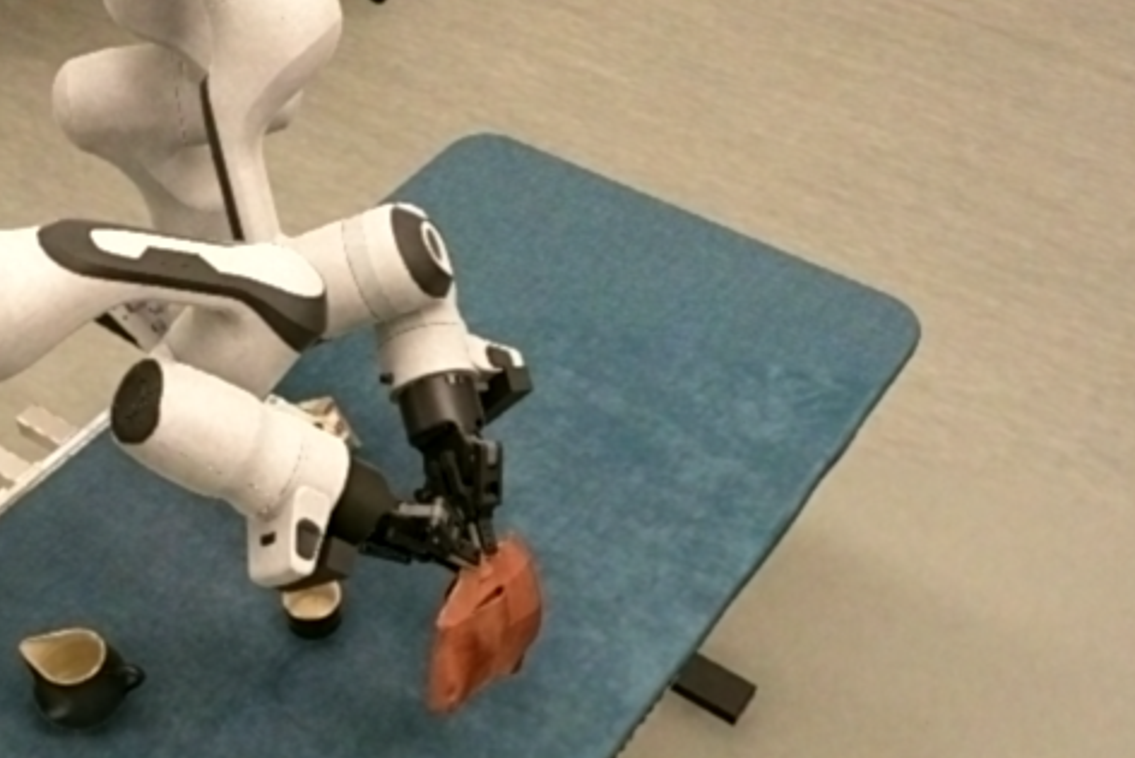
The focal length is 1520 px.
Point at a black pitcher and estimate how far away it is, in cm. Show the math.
Location: (87, 670)
Endpoints: (32, 637), (115, 712)
Apparent size = √((115 - 32)² + (712 - 637)²) = 112 px
Physical size ≈ 10.7 cm
Depth = focal length · physical size / apparent size = 1520 · 10.7 / 112 = 145.2 cm
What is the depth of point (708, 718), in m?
2.338
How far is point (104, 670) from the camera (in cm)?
143.8
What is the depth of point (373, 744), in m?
1.458
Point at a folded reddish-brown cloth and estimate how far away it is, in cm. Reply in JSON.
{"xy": [479, 646], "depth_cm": 134.3}
